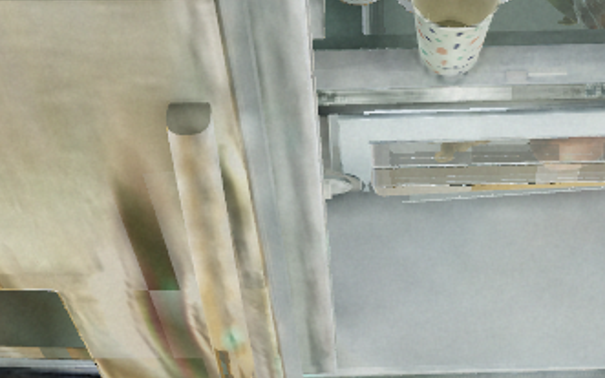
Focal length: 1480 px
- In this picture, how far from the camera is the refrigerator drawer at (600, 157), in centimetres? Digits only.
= 149.9
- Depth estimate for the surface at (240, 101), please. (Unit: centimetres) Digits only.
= 79.5
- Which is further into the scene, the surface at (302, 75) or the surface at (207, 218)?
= surface at (302, 75)
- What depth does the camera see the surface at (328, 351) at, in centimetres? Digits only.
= 143.4
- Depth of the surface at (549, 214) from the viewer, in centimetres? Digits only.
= 157.8
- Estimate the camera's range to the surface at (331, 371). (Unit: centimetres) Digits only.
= 148.8
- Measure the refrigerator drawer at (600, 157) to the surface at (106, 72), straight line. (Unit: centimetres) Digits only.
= 86.0
